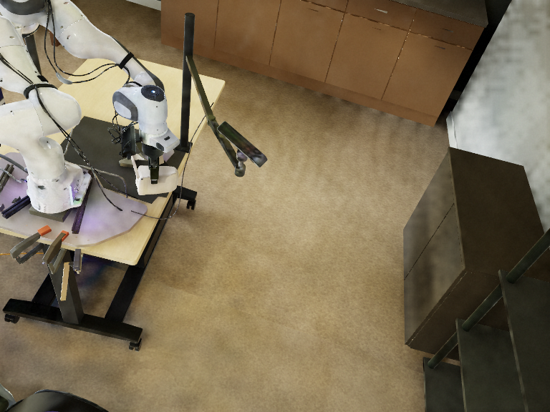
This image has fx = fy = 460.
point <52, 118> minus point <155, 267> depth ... -3.7 ft
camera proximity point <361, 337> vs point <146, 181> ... point <146, 181>
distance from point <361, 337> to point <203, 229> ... 3.4 ft
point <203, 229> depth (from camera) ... 8.6 ft
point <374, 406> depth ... 6.9 ft
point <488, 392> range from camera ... 5.9 ft
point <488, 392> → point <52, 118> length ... 5.9 ft
